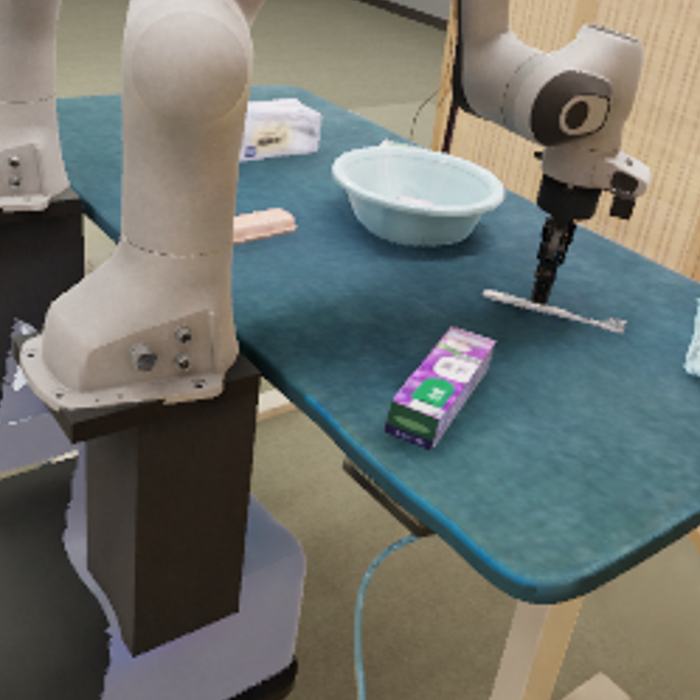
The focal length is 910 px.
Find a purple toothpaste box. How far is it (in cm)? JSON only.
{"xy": [437, 392], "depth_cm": 91.7}
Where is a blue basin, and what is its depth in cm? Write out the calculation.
Position in the image: (456, 212)
Endpoints: (346, 189), (497, 206)
Apparent size = sqrt((497 - 346)^2 + (206 - 189)^2) = 152 px
Physical size: about 21.9 cm
Depth = focal length * physical size / apparent size = 910 * 21.9 / 152 = 131.1 cm
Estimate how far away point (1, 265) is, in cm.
128.3
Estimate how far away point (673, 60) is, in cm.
195.5
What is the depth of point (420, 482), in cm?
85.5
